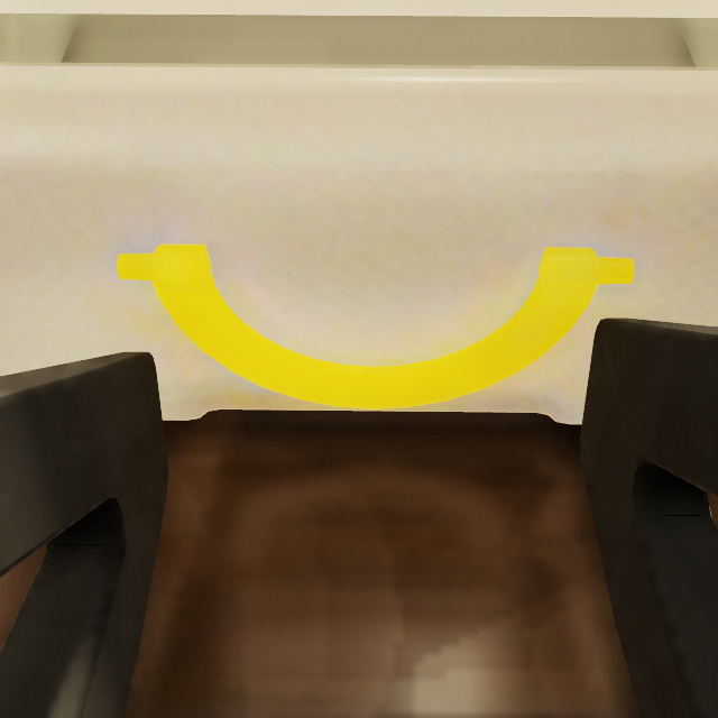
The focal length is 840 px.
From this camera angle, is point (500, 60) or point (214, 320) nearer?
point (214, 320)

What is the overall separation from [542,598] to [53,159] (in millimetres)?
62

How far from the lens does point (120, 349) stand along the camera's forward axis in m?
0.082

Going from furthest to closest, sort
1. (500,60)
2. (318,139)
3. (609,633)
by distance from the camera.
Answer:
(500,60) → (609,633) → (318,139)

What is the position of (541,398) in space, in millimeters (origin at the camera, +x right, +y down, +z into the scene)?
(20, 4, 90)

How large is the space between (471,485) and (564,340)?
21 mm

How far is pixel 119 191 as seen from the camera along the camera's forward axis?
0.066m

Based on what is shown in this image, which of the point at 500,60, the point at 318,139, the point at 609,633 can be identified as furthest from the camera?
the point at 500,60

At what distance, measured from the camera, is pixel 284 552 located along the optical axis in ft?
0.291

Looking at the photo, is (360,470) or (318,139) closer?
(318,139)

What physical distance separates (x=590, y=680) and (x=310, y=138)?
0.057 m

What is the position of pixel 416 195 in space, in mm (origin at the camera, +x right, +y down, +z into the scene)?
(5, -13, 68)

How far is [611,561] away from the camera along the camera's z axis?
6.9 cm

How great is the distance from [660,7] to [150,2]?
0.122ft

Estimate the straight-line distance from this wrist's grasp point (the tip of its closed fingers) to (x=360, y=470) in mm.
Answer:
19

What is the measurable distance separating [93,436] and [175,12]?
0.104 feet

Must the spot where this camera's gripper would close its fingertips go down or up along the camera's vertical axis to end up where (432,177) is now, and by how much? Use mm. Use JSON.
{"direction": "up", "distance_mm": 18}

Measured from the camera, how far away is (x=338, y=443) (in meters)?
0.097

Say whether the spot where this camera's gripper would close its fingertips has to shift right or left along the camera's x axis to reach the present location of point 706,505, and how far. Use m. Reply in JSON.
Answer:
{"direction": "right", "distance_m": 0.025}

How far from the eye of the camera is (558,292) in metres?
0.070

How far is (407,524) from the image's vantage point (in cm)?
9.1

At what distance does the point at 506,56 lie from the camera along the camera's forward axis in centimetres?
13.2

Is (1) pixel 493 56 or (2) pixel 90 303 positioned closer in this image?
(2) pixel 90 303

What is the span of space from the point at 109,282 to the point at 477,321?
0.112 feet

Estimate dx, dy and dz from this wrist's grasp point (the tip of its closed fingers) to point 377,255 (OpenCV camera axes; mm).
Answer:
(0, -13, -4)

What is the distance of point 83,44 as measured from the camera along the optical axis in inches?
5.27

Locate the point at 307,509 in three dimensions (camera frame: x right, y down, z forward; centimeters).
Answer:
(-0.6, 1.7, 9.2)
